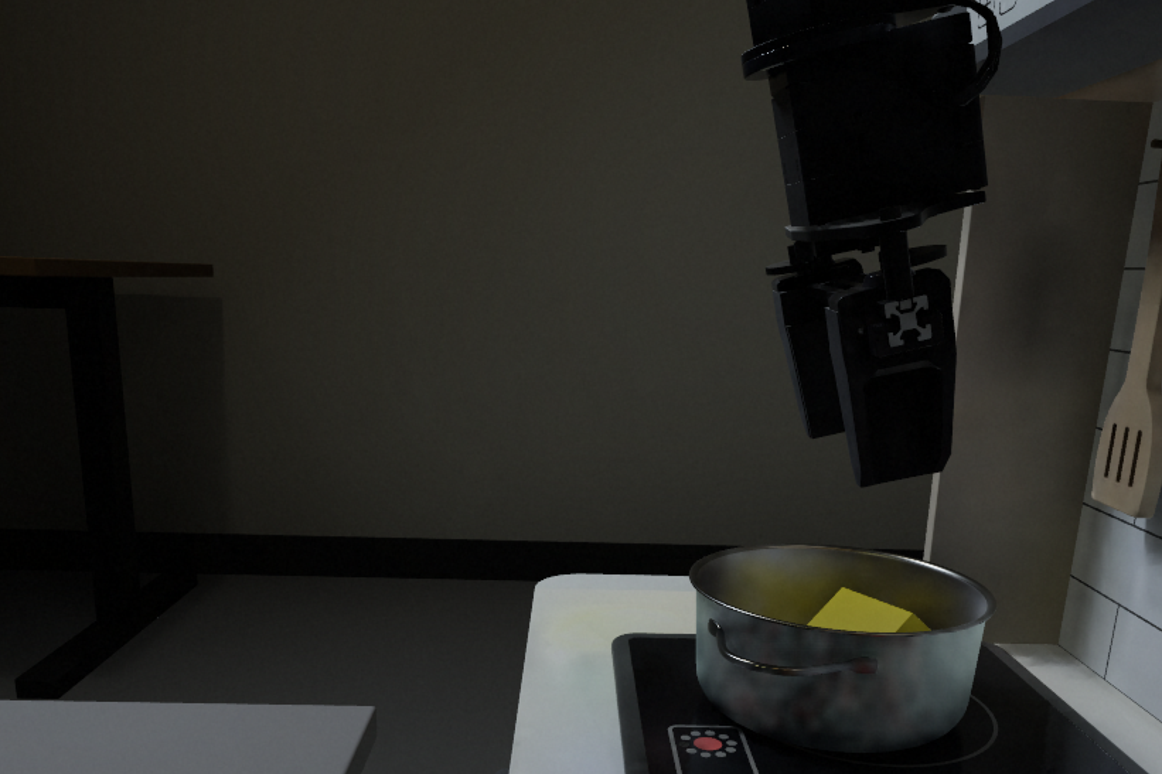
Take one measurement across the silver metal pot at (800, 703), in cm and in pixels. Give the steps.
Real span ≈ 10.5 cm
Edges: (696, 634), (976, 662)
Apparent span = sqrt((976 - 696)^2 + (662 - 634)^2) = 281 px
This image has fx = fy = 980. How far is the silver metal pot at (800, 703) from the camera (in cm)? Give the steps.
Distance = focal length * real span / apparent span = 980 * 10.5 / 281 = 36.6 cm
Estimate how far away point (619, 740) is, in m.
0.381
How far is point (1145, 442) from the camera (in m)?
0.393
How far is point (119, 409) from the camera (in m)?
1.894
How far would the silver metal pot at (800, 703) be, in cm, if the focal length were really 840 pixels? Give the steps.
Distance = focal length * real span / apparent span = 840 * 10.5 / 281 = 31.4 cm
